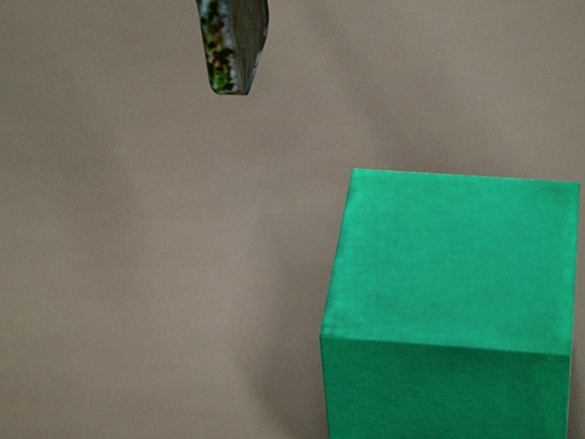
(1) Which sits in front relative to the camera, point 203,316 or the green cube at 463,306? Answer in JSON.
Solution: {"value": "green cube at 463,306"}
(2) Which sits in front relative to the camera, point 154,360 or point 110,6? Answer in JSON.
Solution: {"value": "point 154,360"}
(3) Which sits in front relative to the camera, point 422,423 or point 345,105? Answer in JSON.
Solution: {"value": "point 422,423"}
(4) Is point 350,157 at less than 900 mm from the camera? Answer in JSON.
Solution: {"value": true}
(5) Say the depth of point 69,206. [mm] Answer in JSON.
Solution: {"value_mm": 414}
